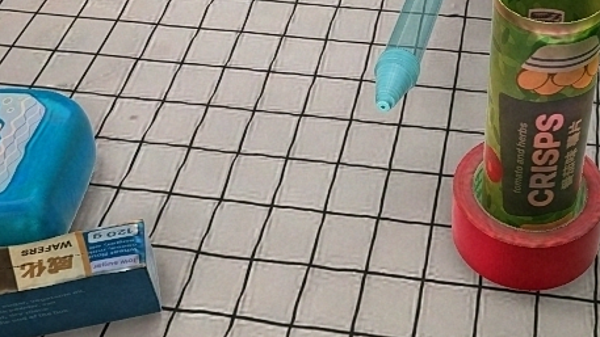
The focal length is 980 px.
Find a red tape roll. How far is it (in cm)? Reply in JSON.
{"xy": [566, 253], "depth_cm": 61.6}
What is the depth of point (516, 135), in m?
0.577
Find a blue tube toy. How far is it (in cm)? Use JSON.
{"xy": [414, 36], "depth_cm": 68.7}
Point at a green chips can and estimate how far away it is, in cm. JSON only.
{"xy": [562, 30], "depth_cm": 52.0}
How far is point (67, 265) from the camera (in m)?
0.600
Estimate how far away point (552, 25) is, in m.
0.518
